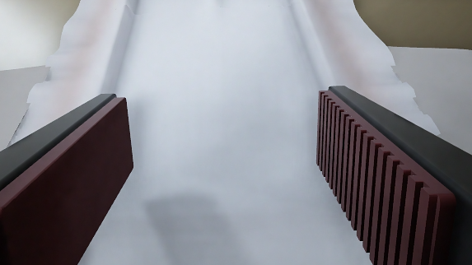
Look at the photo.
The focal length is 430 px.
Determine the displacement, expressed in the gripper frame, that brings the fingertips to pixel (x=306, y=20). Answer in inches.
1 to the right, 1 up, 2 forward

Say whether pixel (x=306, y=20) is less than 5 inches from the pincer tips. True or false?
true

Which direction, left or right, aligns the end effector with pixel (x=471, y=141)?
right

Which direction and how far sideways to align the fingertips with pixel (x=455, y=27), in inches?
4 to the right

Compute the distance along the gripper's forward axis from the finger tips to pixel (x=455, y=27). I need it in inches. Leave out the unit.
2

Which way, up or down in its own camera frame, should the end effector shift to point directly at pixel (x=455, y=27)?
up

